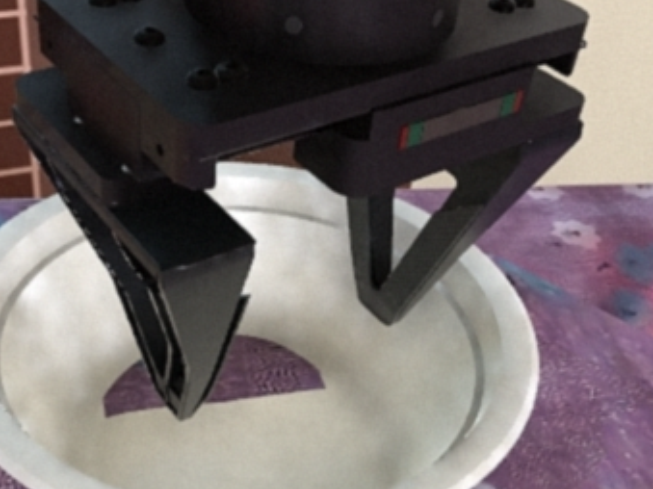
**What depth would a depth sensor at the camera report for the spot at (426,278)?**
25.6 cm

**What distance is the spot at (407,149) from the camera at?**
19.3 cm

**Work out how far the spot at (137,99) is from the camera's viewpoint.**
17.0 cm

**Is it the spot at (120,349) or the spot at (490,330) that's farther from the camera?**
The spot at (120,349)

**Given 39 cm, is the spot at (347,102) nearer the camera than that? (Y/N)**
Y

